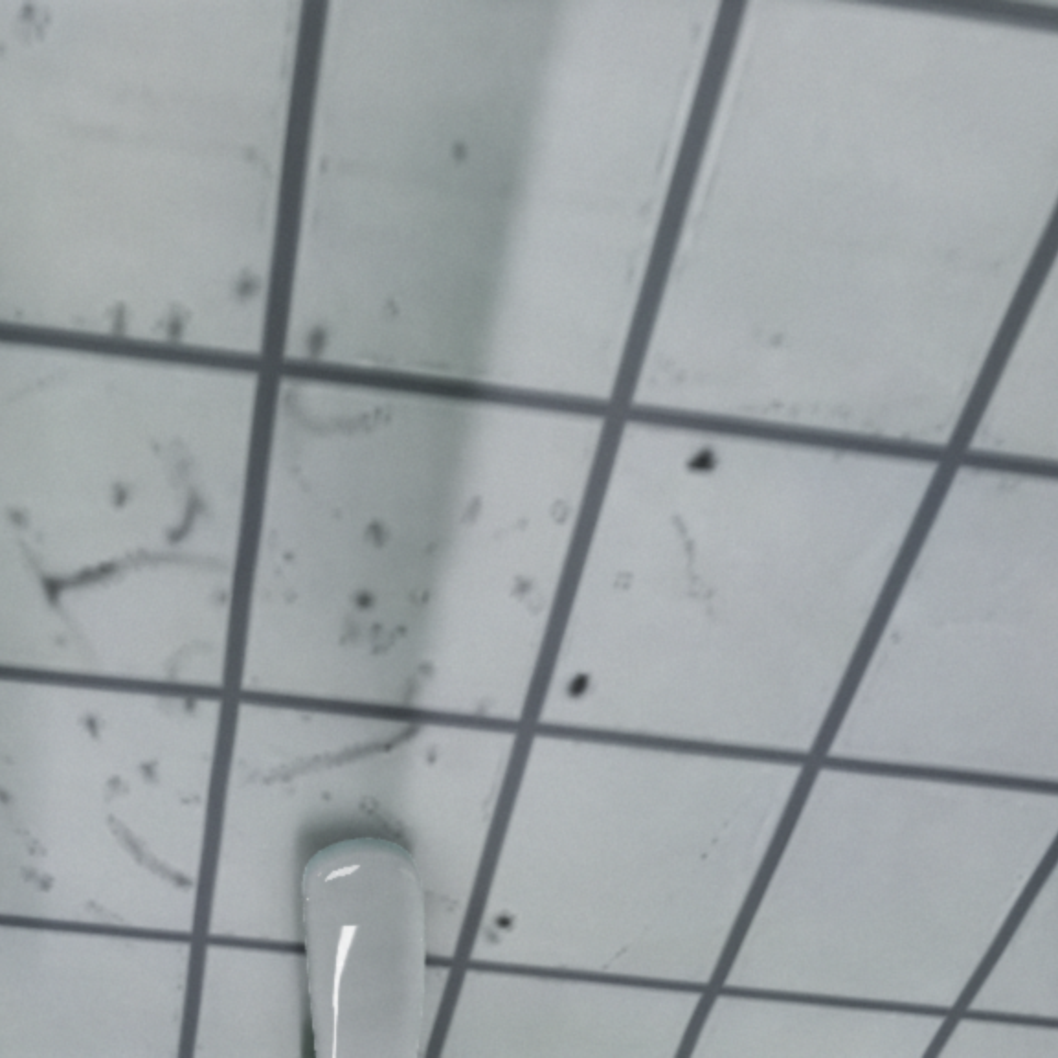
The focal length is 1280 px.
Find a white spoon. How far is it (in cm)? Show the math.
Location: (375, 904)
Endpoints: (306, 947), (423, 947)
Apparent size = 423 − 306 = 117 px
True size ≈ 1.6 cm
Distance = focal length × true size / apparent size = 1280 × 1.6 / 117 = 17.5 cm
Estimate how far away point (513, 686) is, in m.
0.17
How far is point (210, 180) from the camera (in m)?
0.13
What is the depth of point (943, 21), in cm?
12.3
